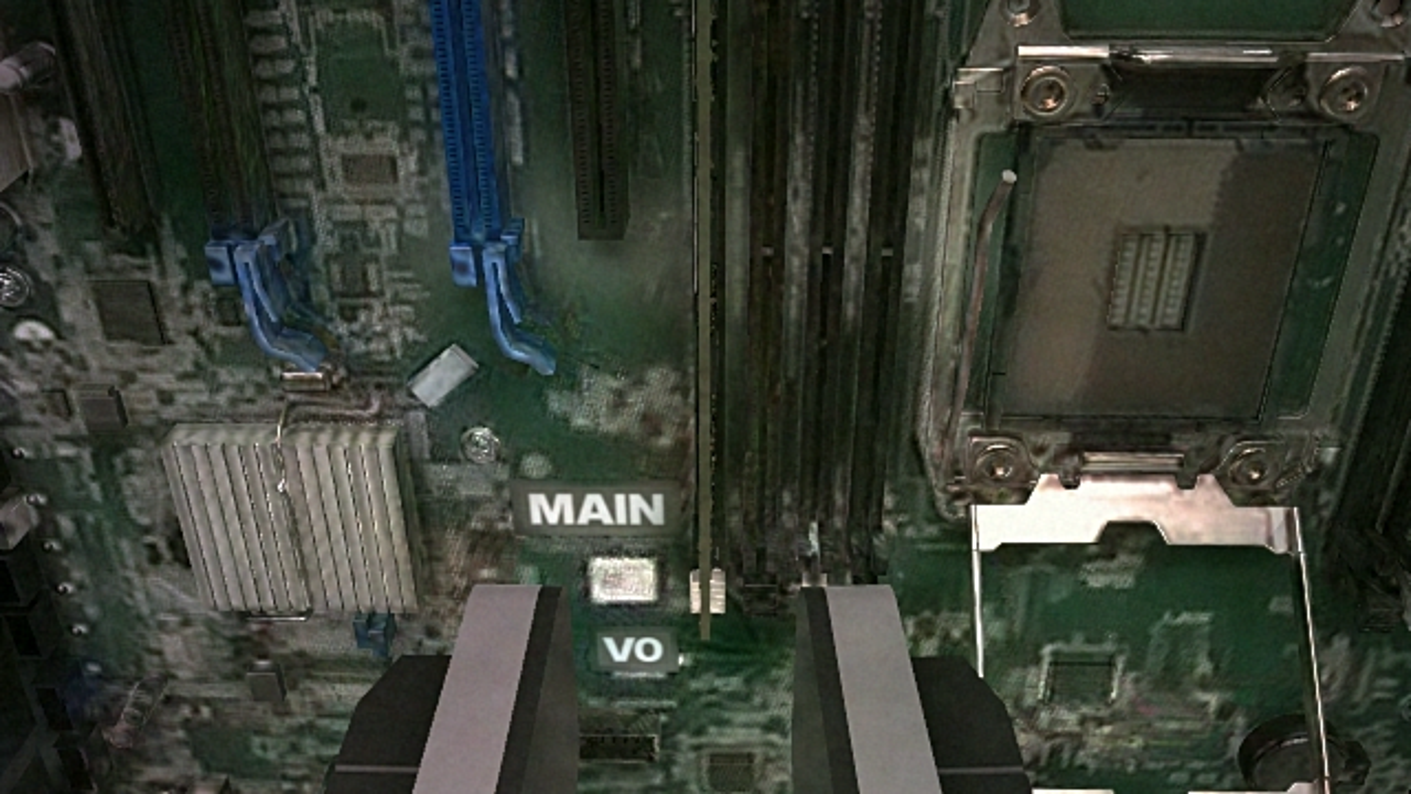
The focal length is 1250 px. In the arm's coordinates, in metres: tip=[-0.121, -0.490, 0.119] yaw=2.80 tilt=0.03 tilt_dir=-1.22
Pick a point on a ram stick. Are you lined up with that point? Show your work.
Ram stick: pixel (702, 420)
Where the gripper would land: (705, 230)
Offset right in the picture ~ 0.000 m
Offset up in the picture ~ -0.032 m
Picture right, in the arm's axes = (cos(yaw), sin(yaw)) = (cos(2.80), sin(2.80)) = (-0.942, 0.335)
Picture up, in the arm's axes = (-sin(yaw), cos(yaw)) = (-0.335, -0.942)
Move = offset right * picture right + offset up * picture up = 0.000 * (-0.942, 0.335) + (-0.032) * (-0.335, -0.942) = (0.011, 0.030) m
Goal = tip + move = (-0.121, -0.490) + (0.011, 0.030) = (-0.110, -0.460) m
Length of the move = sqrt(0.011**2 + 0.030**2) = 0.032 m
Lined up (within 0.02 m)? 0.032 >= 0.02, so no
